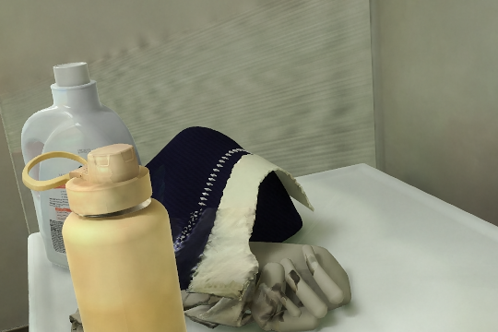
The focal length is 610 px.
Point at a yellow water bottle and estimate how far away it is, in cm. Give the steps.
Position in the image: (136, 313)
Opposite edges: (79, 313), (181, 296)
Apparent size = √((181 − 79)² + (313 − 296)²) = 103 px
True size ≈ 9.0 cm
Distance = focal length × true size / apparent size = 610 × 9.0 / 103 = 53.3 cm
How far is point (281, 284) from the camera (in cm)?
71.4
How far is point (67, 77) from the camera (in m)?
0.836
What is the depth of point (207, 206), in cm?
77.2
